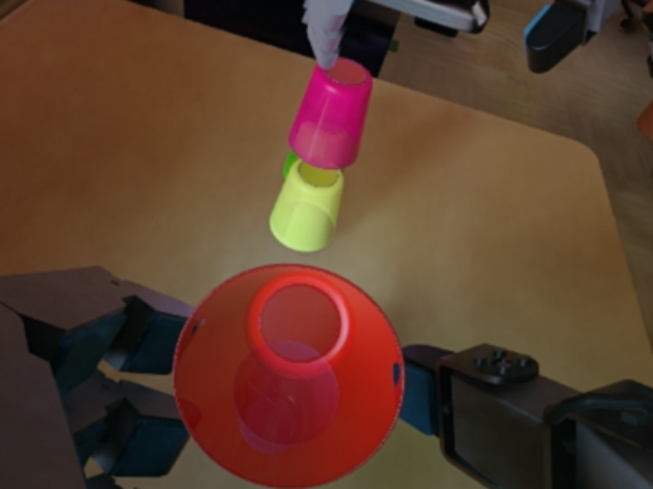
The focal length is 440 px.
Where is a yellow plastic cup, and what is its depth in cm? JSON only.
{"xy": [306, 227], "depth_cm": 46.5}
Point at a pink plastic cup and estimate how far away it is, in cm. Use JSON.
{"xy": [326, 116], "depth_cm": 40.7}
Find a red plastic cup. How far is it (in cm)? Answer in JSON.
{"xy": [311, 365], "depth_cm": 23.0}
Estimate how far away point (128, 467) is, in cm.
14.5
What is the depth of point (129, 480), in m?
0.336
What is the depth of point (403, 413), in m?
0.152
